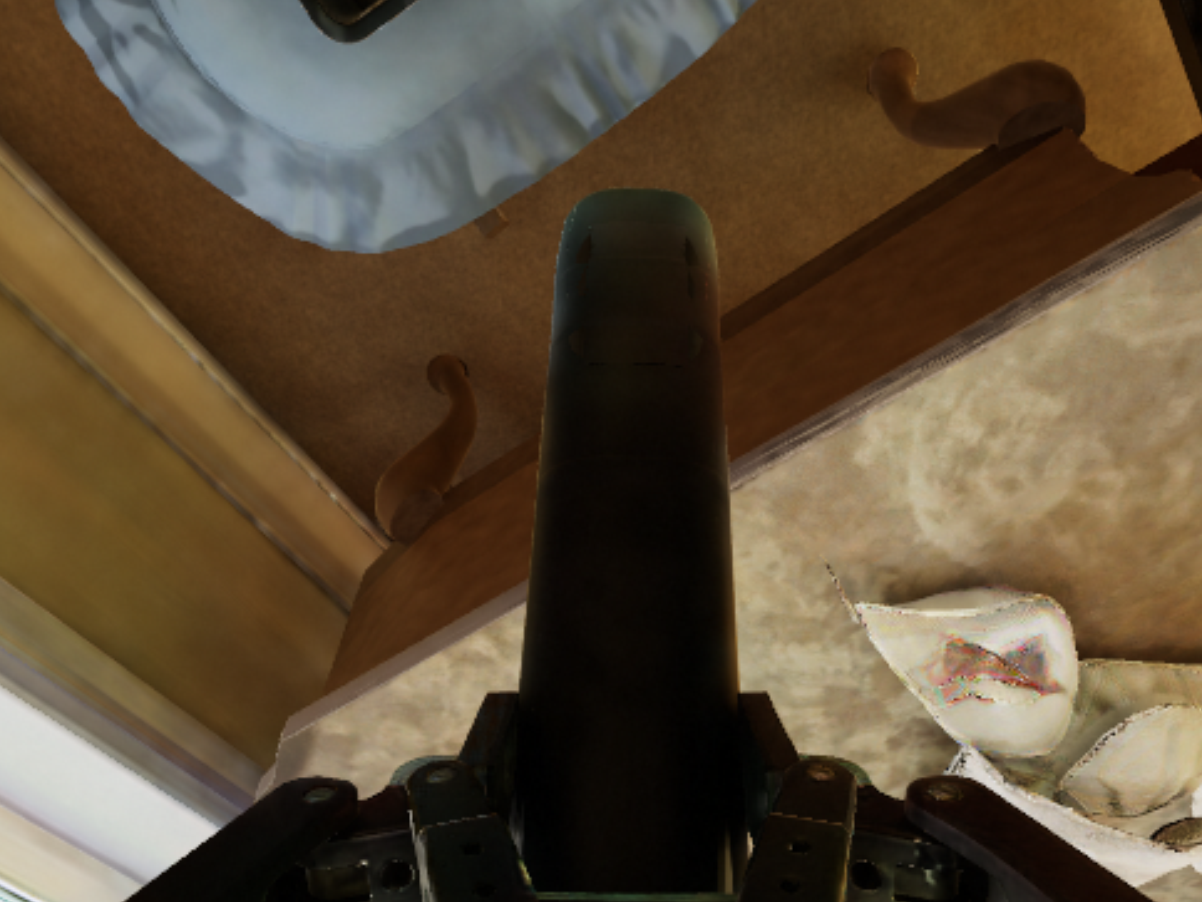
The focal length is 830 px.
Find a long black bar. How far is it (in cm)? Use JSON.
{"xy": [594, 754], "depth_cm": 16.2}
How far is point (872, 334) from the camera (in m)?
0.484
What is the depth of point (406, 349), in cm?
92.2
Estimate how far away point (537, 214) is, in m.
0.850
